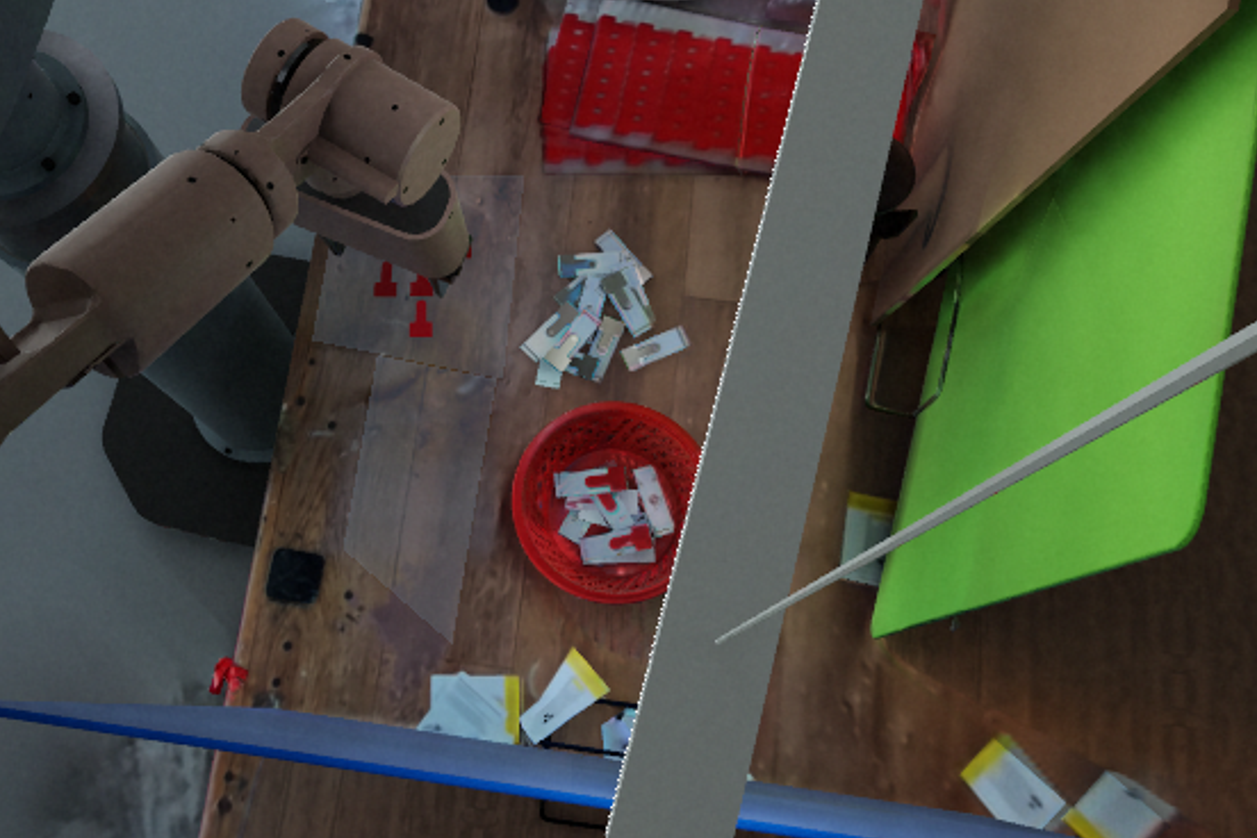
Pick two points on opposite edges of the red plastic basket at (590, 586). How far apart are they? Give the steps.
True span ≈ 17.1 cm
Edges: (575, 596), (623, 403)
Span in pixels = √((623 - 575)² + (596 - 403)²) = 199 px
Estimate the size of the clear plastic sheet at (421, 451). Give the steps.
True span ≈ 21.4 cm
Edges: (397, 596), (436, 366)
Span in pixels = √((436 - 397)² + (596 - 366)²) = 233 px
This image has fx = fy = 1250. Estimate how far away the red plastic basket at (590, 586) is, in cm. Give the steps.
Distance from the camera = focal length × true span / span in pixels = 1250 × 17.1 / 199 = 107.4 cm
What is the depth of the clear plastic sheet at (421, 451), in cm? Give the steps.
Distance from the camera = focal length × true span / span in pixels = 1250 × 21.4 / 233 = 114.8 cm
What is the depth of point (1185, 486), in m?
0.537
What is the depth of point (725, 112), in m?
1.226
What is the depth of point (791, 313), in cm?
46.6
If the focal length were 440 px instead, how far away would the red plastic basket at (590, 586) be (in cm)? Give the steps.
Distance from the camera = focal length × true span / span in pixels = 440 × 17.1 / 199 = 37.8 cm
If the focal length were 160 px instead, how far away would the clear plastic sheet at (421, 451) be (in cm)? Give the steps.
Distance from the camera = focal length × true span / span in pixels = 160 × 21.4 / 233 = 14.7 cm
